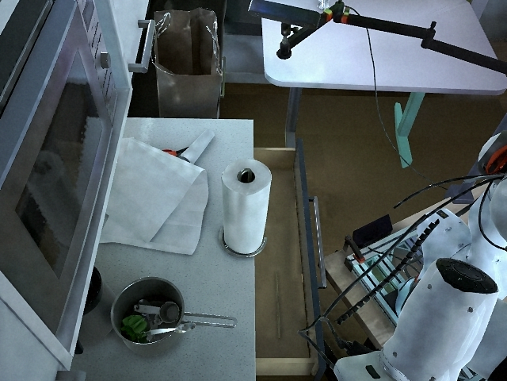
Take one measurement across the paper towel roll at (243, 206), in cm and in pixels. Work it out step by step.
Real size: about 11.5 cm
Edge pixels: (222, 206), (267, 206)
Size in pixels = 267 - 222 = 45 px
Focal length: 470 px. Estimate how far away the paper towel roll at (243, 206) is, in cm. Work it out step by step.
Distance from the camera = focal length * real size / size in pixels = 470 * 11.5 / 45 = 120.1 cm
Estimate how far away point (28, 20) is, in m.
0.637
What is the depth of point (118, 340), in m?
1.171
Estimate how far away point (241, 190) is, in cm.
111.1
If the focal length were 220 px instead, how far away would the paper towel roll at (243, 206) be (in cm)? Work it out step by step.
Distance from the camera = focal length * real size / size in pixels = 220 * 11.5 / 45 = 56.2 cm
